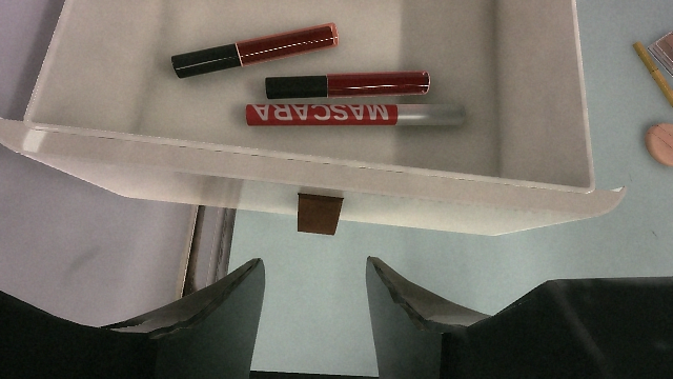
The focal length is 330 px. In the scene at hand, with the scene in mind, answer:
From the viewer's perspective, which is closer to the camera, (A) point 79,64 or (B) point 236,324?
(B) point 236,324

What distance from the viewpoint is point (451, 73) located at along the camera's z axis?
23.0cm

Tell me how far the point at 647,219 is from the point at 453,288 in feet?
0.860

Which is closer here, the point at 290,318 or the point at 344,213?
the point at 344,213

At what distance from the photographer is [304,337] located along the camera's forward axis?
33.3 centimetres

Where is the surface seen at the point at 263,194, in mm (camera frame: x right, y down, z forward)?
(-34, 2, 155)

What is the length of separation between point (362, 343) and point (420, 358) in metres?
0.295

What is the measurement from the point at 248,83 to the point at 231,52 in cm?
2.1

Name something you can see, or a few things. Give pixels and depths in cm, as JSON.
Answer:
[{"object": "dark red lip gloss tube", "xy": [280, 47], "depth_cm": 20.8}, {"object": "gold pencil", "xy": [661, 85], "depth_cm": 44.5}, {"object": "red cylinder", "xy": [360, 113], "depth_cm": 20.2}]

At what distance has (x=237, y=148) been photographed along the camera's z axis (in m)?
0.134

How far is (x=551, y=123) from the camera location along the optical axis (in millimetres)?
173

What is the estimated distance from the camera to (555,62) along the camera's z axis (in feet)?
0.576

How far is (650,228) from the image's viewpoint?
39.7cm

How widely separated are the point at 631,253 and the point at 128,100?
1.710ft

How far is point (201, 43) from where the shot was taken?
21.8 cm

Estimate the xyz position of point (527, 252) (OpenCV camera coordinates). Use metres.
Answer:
(0.217, 0.071, 0.376)

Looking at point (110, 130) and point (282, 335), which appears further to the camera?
point (282, 335)

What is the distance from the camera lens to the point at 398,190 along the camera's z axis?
0.449ft
